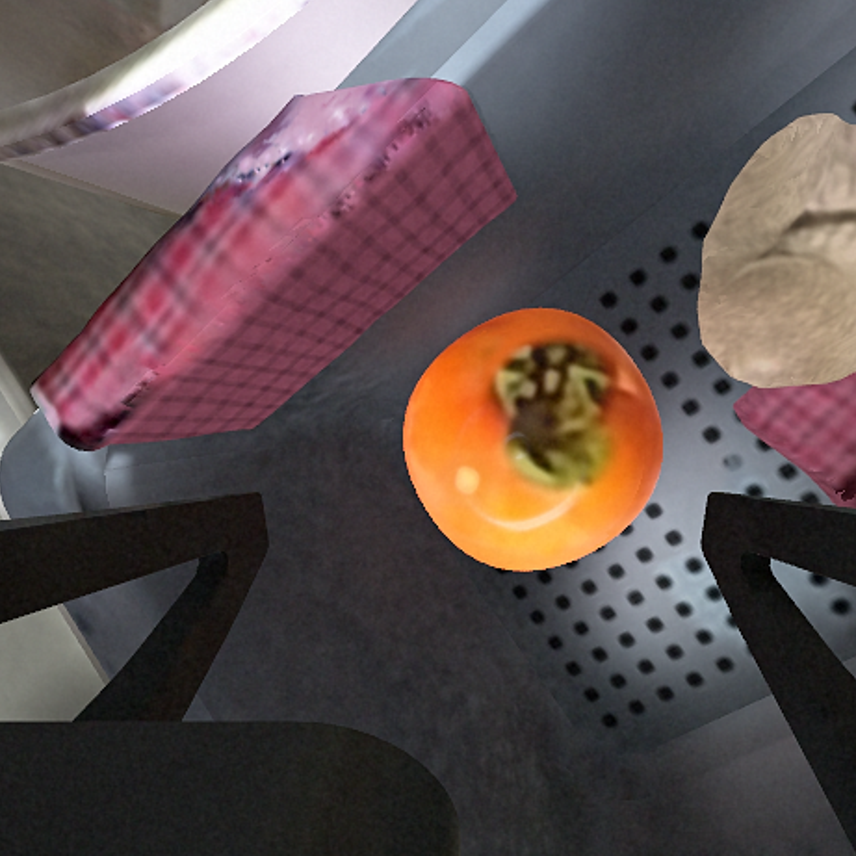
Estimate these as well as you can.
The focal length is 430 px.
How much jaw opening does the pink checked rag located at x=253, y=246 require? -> 1.9 inches
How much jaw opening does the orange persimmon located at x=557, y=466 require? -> 2.9 inches
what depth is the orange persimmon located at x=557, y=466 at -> 4.6 inches
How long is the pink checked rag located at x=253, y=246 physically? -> 4.5 inches
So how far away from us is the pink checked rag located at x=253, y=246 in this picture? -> 3.3 inches
